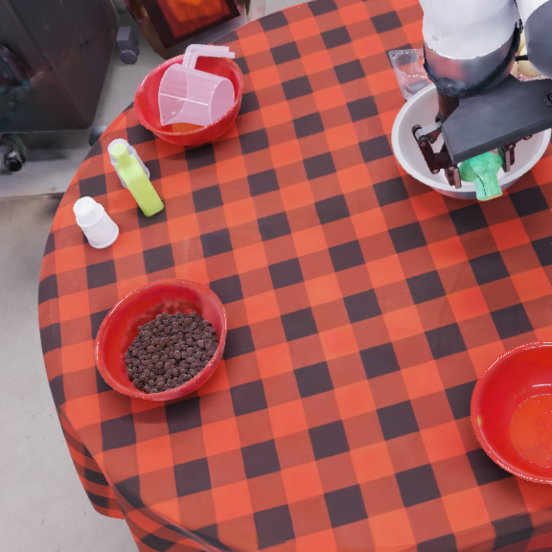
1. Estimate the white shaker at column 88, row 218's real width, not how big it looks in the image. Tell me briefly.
Looks like 0.04 m.
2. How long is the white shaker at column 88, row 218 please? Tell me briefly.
I make the white shaker at column 88, row 218 about 0.08 m.
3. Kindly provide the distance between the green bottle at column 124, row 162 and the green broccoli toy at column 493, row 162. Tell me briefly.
About 0.48 m.
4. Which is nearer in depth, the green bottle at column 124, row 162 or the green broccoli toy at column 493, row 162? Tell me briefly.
The green broccoli toy, it seems.
